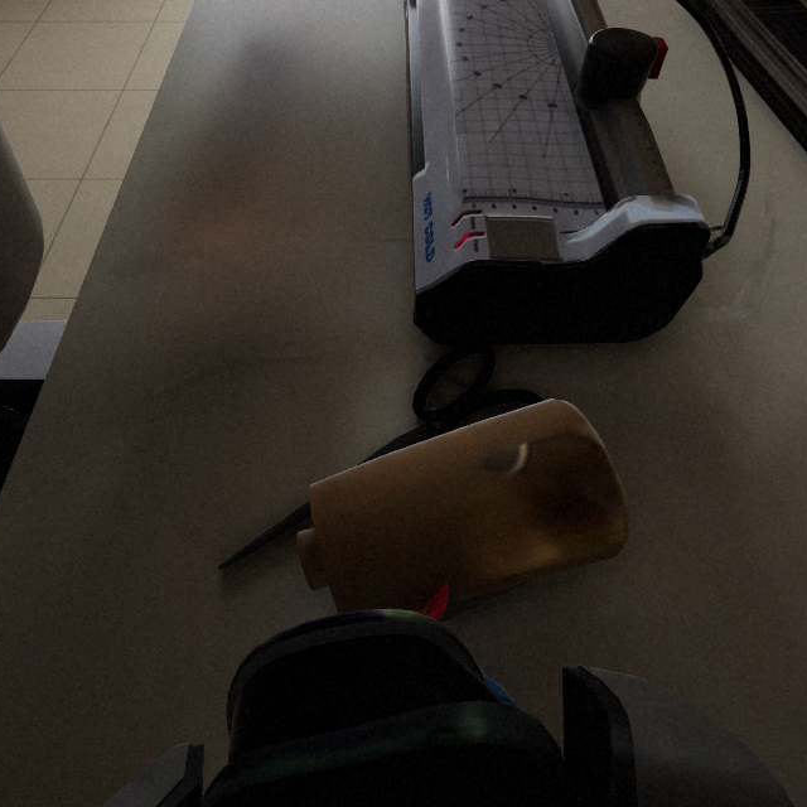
fingertips to the white laminator at pixel <559, 232>: 7.8 cm right / 16.1 cm up / 14.0 cm forward.
the black cord at pixel <744, 131> in-plane gripper correction: 20.5 cm right / 24.4 cm up.
the black cord at pixel <744, 131> depth estimate: 31.0 cm.
